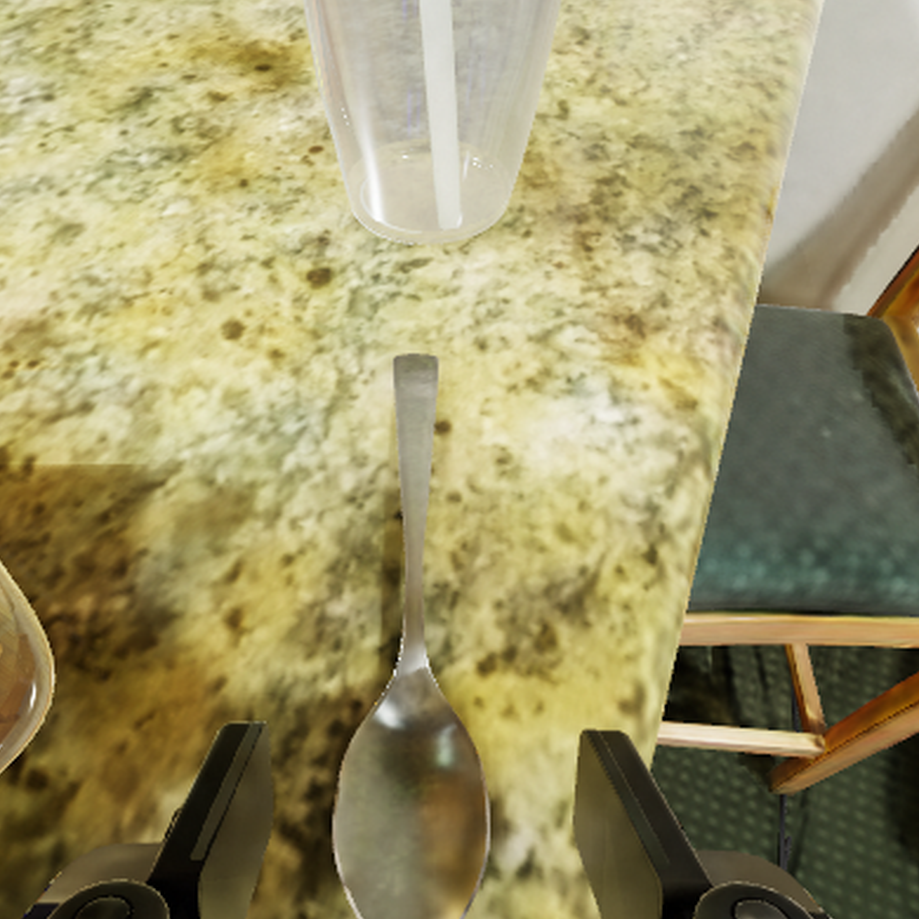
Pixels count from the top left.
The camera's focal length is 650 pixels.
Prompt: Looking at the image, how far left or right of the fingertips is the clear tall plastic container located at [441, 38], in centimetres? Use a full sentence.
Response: The TCP must translate sideways to align with the clear tall plastic container located at [441, 38], by 0.6 centimeters right.

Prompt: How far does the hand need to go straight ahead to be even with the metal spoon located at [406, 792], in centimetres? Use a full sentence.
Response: The forward distance from the fingertips along the gripper's axis to the metal spoon located at [406, 792] is 2.8 centimeters.

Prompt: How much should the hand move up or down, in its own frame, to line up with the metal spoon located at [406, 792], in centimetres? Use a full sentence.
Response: In the eye-in-hand camera, the up/down gap between the gripper's aim and the metal spoon located at [406, 792] is 2.5 centimeters down.

